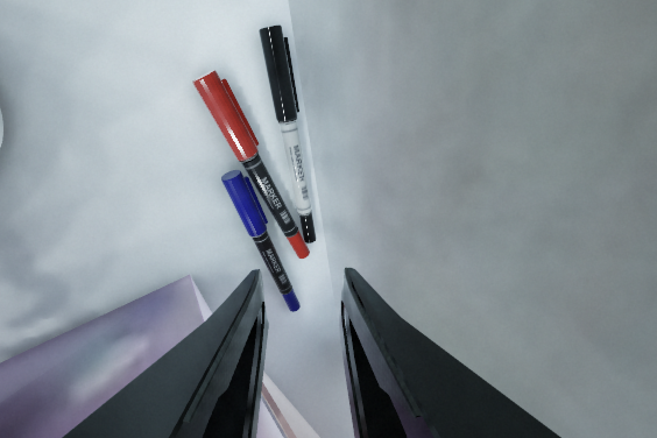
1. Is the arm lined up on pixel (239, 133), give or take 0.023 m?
nope
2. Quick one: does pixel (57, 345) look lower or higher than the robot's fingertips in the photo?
lower
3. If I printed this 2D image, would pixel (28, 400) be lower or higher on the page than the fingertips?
lower
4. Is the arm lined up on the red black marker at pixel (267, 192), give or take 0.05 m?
yep
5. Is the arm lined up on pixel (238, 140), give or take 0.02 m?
nope
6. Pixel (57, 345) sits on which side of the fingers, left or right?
left
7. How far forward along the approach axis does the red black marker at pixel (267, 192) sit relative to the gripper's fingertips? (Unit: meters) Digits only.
0.079
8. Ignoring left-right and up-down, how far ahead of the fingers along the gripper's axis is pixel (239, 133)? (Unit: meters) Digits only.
0.074
